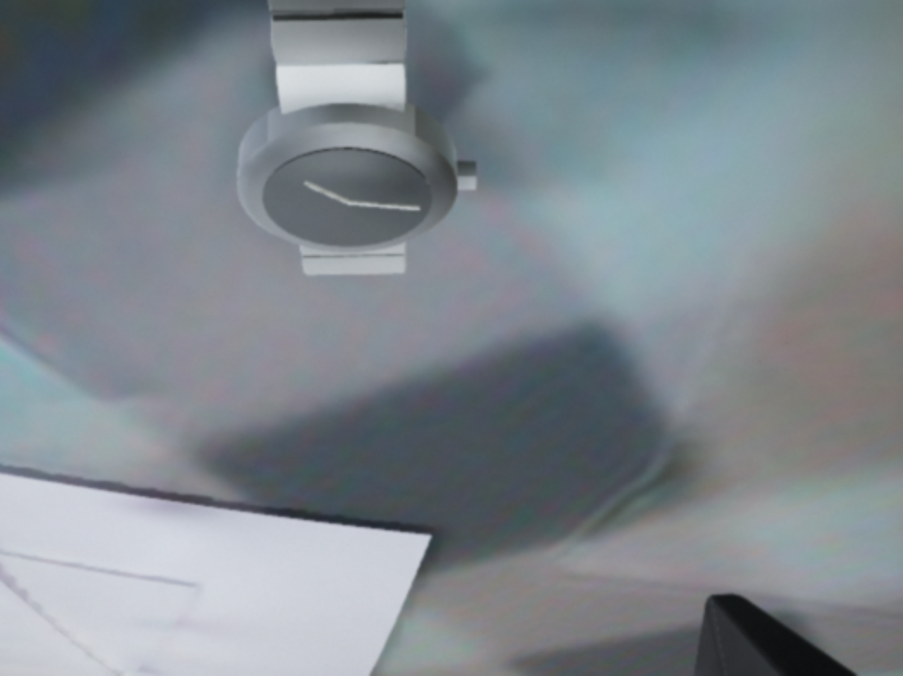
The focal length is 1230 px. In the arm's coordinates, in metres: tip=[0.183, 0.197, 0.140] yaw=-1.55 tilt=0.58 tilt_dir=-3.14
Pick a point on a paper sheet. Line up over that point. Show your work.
Paper sheet: pixel (124, 631)
Where the gripper would land: (346, 38)
Gap right in the picture ≈ -0.076 m
Gap up in the picture ≈ -0.291 m
Picture right, in the arm's axes = (cos(yaw), sin(yaw)) = (cos(-1.55), sin(-1.55)) = (0.021, -1.000)
Picture up, in the arm's axes = (-sin(yaw), cos(yaw)) = (1.000, 0.021)
Move = gap right · picture right + gap up · picture up = -0.076 · (0.021, -1.000) + (-0.291) · (1.000, 0.021) = (-0.293, 0.070) m
Goal = tip + move = (0.183, 0.197) + (-0.293, 0.070) = (-0.110, 0.267) m
Length of the move = √((-0.293)² + 0.070²) = 0.301 m
Lined up before moving (within 0.02 m)? 0.301 ≥ 0.02, so no
